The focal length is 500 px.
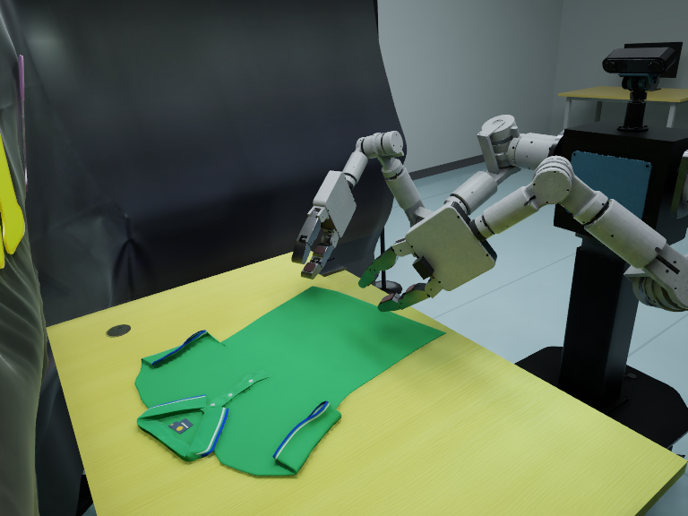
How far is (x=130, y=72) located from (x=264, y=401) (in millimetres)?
1190

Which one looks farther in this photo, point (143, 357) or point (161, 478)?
point (143, 357)

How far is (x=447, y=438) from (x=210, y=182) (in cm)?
123.3

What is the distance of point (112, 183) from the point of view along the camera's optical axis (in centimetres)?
154.8

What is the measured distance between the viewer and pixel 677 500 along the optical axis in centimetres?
154.6

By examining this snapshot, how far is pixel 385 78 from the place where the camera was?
2.207 metres

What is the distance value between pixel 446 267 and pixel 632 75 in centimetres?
70.2

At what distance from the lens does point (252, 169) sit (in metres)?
1.810

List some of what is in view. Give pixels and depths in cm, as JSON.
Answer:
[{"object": "green polo shirt", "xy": [283, 399], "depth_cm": 96.4}]

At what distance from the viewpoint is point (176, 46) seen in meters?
1.669

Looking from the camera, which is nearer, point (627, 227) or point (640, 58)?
point (627, 227)

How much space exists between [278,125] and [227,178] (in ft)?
1.002

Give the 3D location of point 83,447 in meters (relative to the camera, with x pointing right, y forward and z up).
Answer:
(-0.464, 0.882, -0.337)

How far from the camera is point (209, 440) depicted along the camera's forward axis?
0.860 m

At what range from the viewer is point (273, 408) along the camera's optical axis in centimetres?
94.2

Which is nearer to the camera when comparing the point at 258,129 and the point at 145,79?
the point at 145,79

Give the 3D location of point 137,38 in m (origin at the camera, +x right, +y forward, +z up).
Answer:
(-0.660, 1.582, 0.700)

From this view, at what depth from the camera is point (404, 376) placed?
3.316ft
